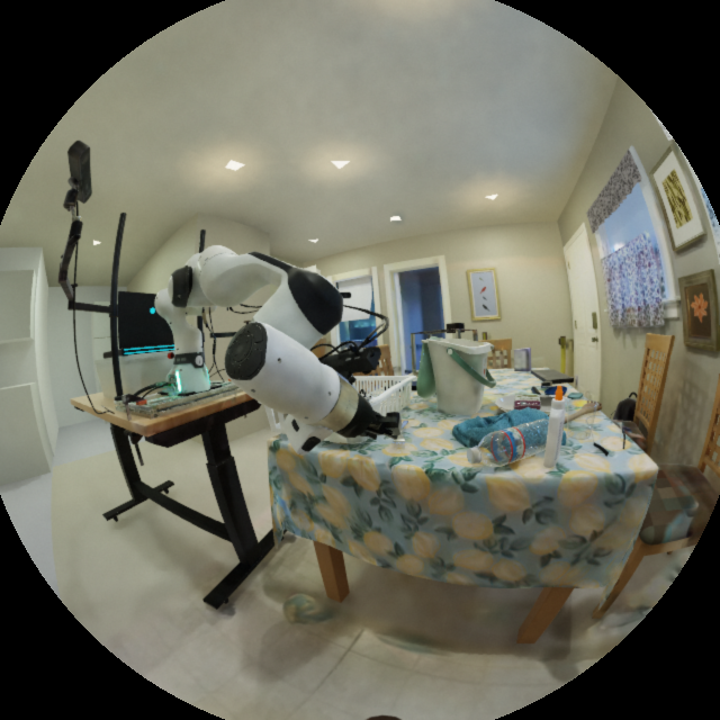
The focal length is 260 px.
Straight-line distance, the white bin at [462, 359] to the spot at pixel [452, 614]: 93.5 centimetres.
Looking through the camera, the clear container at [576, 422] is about 43.2 centimetres away.
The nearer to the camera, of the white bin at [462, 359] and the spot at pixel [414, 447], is the spot at pixel [414, 447].
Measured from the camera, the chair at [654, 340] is 79.0 centimetres away.
